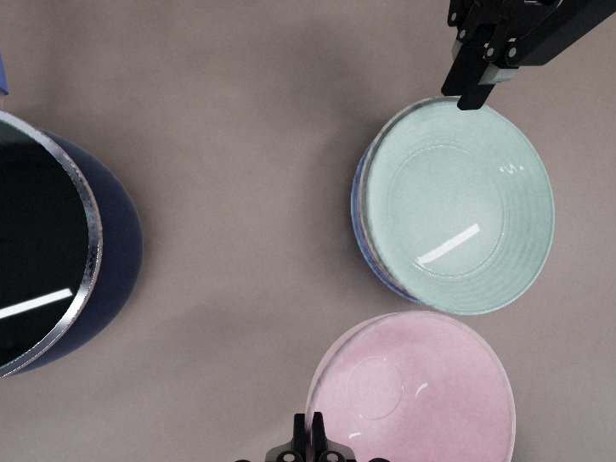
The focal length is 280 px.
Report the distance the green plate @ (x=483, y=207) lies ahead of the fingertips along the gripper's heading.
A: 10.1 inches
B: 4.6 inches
B
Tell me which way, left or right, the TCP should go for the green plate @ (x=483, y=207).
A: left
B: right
B
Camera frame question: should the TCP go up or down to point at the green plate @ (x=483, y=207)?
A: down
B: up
B
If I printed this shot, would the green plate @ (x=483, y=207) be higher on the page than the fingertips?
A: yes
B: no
A
